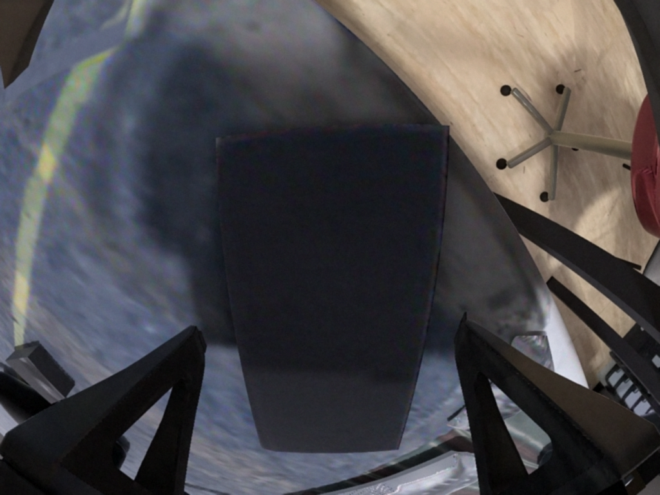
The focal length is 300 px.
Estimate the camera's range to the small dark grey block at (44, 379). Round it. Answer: 0.12 metres or so.
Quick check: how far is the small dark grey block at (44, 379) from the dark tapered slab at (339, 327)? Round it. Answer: Around 0.21 metres, point to point.
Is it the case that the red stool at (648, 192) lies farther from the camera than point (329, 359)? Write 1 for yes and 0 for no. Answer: 1
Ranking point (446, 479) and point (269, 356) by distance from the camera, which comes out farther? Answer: Point (446, 479) is further away.
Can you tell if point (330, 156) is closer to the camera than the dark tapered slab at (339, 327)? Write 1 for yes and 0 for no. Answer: 1
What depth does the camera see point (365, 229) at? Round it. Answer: I'd say 0.08 metres.
